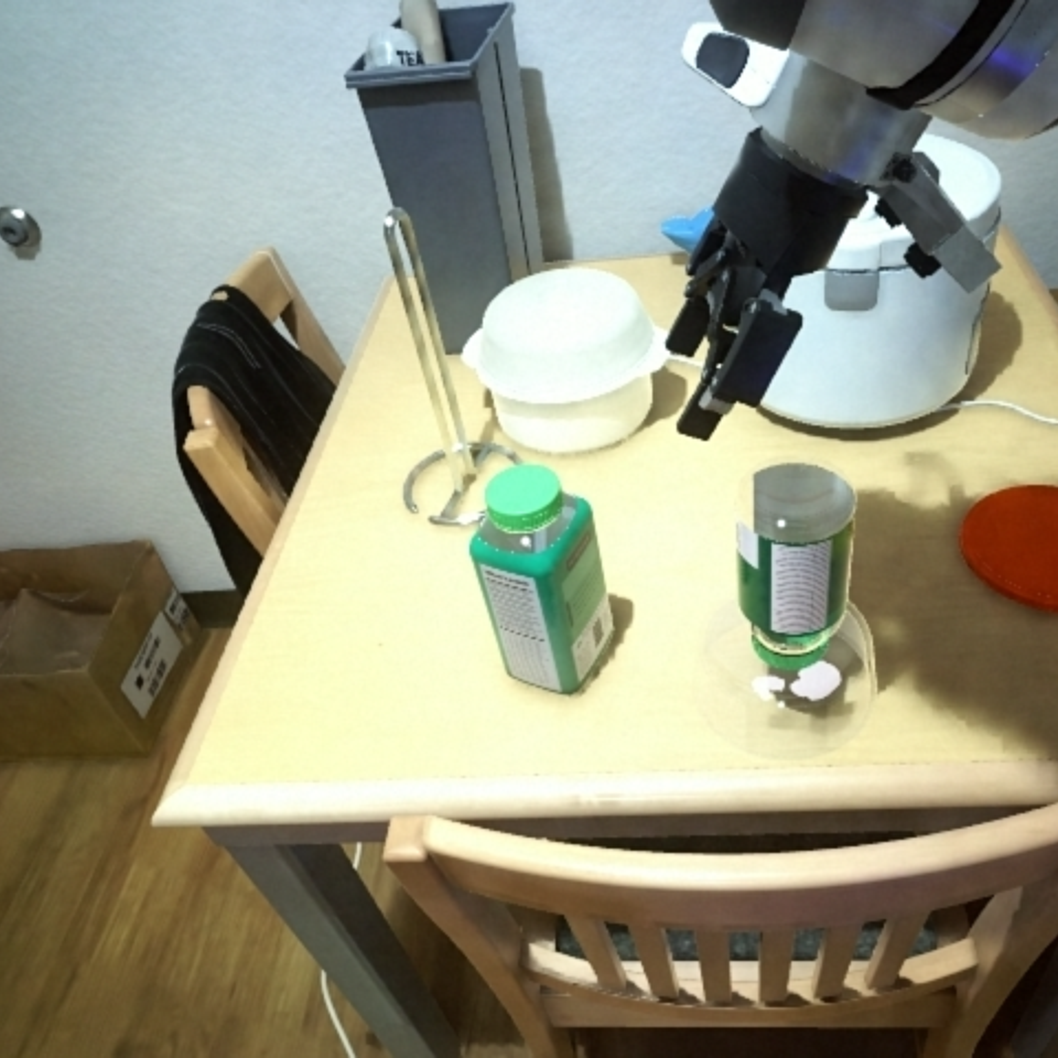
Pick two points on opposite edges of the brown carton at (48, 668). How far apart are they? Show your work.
Physical size ≈ 41.6 cm
Endpoints: (45, 549), (52, 760)
Apparent size = √((52 - 45)² + (760 - 549)²) = 211 px
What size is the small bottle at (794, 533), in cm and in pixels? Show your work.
Physical size ≈ 14.7 cm
Endpoints: (794, 454), (794, 654)
Apparent size = 654 - 454 = 200 px
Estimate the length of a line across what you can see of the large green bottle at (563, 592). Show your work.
Physical size ≈ 10.2 cm
Endpoints: (489, 615), (606, 580)
Apparent size = √((606 - 489)² + (615 - 580)²) = 122 px
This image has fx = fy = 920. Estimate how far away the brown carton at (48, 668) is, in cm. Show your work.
Distance = focal length × physical size / apparent size = 920 × 41.6 / 211 = 181.4 cm
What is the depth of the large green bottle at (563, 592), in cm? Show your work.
Distance = focal length × physical size / apparent size = 920 × 10.2 / 122 = 76.9 cm
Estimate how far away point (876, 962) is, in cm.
72.7
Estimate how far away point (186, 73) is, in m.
1.226
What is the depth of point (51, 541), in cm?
184.7
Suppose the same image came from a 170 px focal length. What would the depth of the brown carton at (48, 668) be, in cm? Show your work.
Distance = focal length × physical size / apparent size = 170 × 41.6 / 211 = 33.5 cm
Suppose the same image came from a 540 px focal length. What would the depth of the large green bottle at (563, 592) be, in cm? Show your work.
Distance = focal length × physical size / apparent size = 540 × 10.2 / 122 = 45.1 cm
